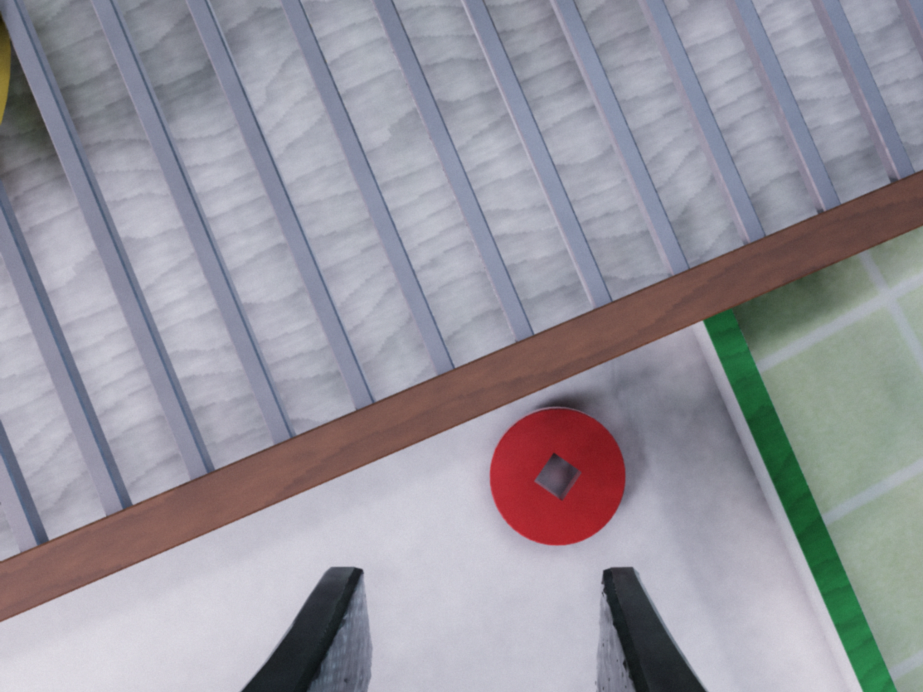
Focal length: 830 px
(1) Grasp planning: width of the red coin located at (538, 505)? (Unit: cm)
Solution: 3.0 cm
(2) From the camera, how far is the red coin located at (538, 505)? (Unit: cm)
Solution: 18.3 cm
